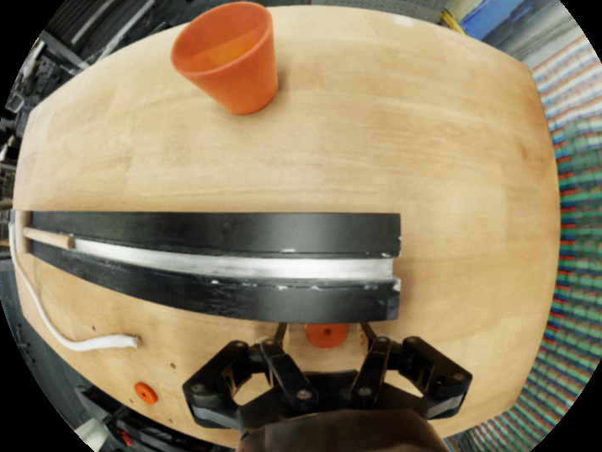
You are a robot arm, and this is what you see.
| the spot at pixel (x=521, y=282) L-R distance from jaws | 24.9 cm to the right |
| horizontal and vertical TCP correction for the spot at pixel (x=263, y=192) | 5.1 cm to the left and 11.6 cm up |
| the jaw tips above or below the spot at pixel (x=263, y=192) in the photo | below |
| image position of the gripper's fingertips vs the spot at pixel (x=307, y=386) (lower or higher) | higher |
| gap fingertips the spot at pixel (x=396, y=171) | 15.0 cm |
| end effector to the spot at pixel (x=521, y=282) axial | 0.8 cm |
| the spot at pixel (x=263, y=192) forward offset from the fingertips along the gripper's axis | 1.1 cm |
